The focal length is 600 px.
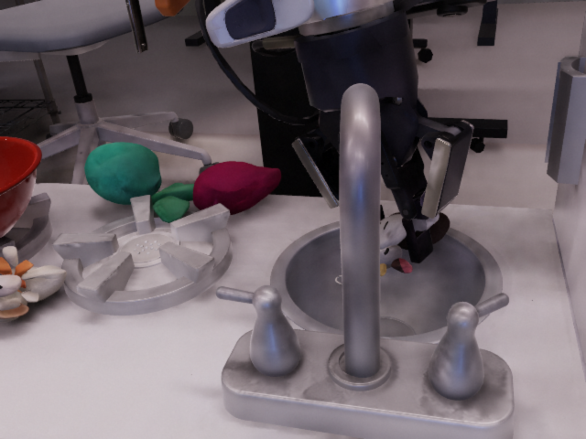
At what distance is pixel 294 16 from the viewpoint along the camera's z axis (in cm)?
35.0

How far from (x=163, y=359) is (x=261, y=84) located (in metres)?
0.449

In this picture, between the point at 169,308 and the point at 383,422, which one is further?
the point at 169,308

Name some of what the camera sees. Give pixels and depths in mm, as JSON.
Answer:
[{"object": "magenta plush toy", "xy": [227, 185], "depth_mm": 507}, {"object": "toy tap knob", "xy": [461, 377], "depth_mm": 296}, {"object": "toy tap spout", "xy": [361, 360], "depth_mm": 312}]

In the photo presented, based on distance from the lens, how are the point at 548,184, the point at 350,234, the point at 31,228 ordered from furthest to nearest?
1. the point at 548,184
2. the point at 31,228
3. the point at 350,234

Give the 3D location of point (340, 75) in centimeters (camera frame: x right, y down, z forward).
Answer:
(2.9, -8.9, 36.8)

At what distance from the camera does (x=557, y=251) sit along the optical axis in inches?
17.46

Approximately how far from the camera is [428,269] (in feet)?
1.612

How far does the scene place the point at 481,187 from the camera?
145.2cm

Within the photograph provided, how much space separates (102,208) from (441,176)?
33.0 centimetres

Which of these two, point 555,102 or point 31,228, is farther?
point 31,228

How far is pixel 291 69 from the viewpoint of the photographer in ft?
2.364

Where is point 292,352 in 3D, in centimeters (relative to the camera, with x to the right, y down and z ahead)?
(0.0, 7.2, 32.5)

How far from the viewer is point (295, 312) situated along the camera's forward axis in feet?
1.322

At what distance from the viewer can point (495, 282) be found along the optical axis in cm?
41.5

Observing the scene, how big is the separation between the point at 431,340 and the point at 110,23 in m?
1.140

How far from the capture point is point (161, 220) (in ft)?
1.689

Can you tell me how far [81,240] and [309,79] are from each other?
217 millimetres
